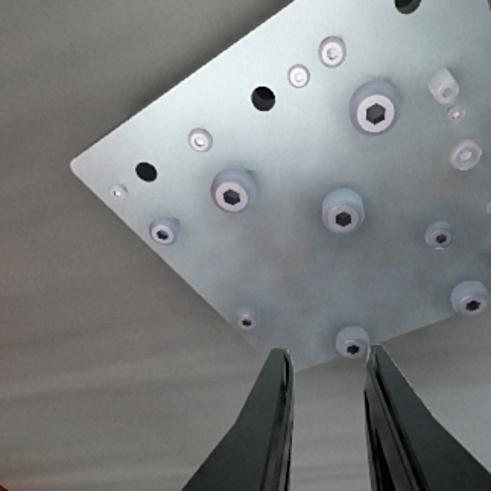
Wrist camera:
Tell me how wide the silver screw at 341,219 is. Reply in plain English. I'd put it at 0.011 m.
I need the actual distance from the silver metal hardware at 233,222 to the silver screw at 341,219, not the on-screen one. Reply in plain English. 0.034 m or so.
